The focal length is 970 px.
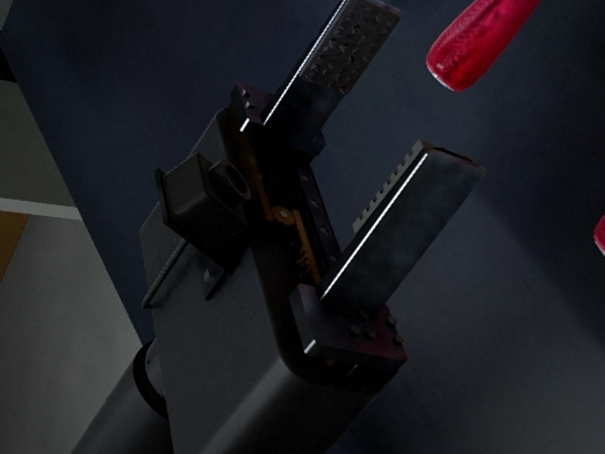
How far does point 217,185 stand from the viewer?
0.33 metres

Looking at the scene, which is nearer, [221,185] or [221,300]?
[221,185]

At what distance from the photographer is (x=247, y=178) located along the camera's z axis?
37.1 centimetres

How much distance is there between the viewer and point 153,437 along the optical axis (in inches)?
15.86

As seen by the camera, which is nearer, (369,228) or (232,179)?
(369,228)

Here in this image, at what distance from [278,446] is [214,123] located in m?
0.14

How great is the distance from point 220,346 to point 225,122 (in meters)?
0.10

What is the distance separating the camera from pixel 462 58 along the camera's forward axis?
0.43 meters

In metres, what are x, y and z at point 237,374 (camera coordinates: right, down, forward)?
(-0.022, 0.051, 0.333)

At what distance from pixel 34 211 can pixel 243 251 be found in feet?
3.35

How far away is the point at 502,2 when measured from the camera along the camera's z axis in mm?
422

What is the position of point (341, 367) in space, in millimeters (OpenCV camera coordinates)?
(13, 47, 324)

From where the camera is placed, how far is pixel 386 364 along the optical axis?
31.9cm

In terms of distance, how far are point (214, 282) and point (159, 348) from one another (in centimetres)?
5.0

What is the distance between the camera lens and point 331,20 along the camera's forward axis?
35.6 cm

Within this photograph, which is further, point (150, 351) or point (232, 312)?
point (150, 351)

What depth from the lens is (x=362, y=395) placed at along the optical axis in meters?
0.32
